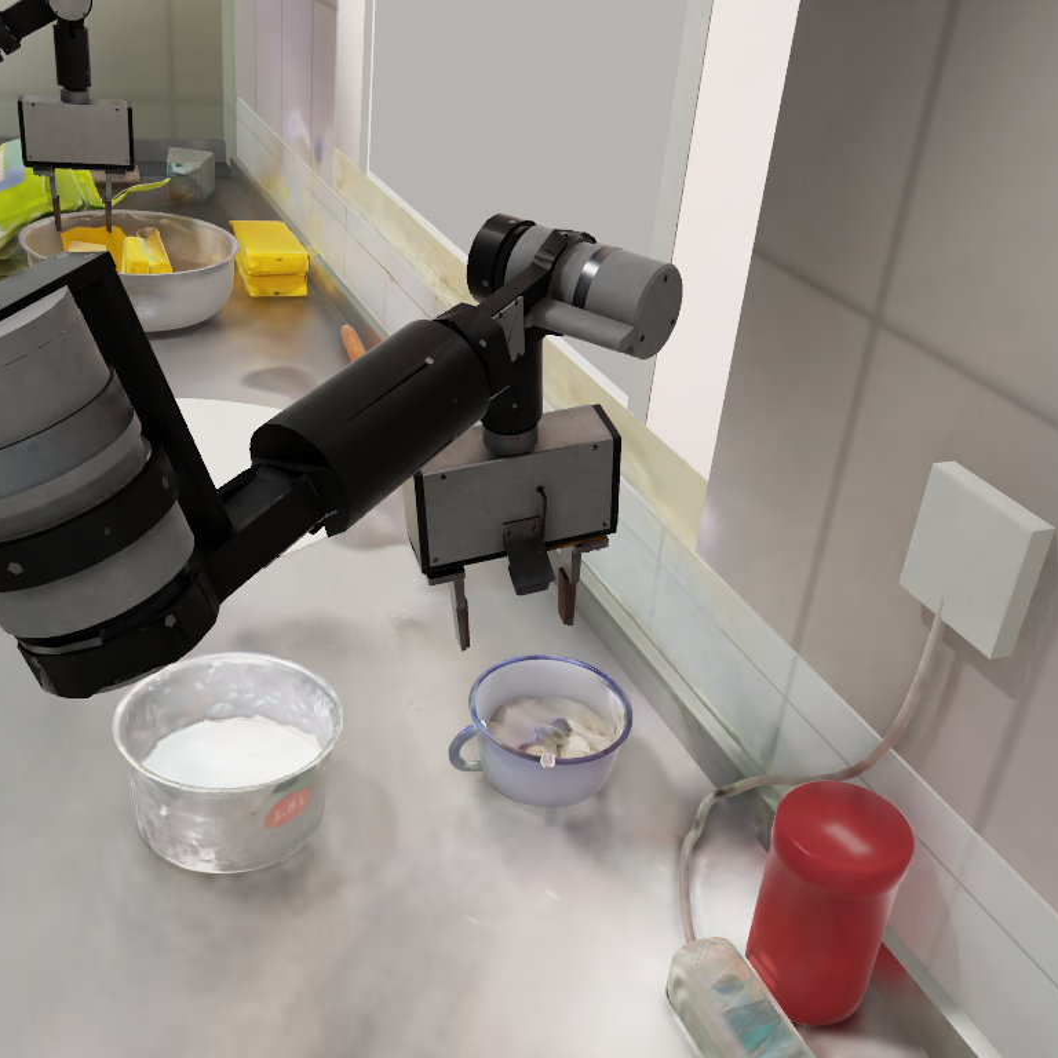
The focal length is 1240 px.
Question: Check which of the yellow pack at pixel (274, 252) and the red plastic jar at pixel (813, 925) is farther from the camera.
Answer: The yellow pack, it's more distant.

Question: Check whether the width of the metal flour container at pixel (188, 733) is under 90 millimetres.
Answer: no

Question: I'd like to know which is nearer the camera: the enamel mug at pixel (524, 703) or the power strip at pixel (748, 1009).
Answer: Should be the power strip.

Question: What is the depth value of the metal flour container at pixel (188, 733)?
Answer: About 954 millimetres from the camera.

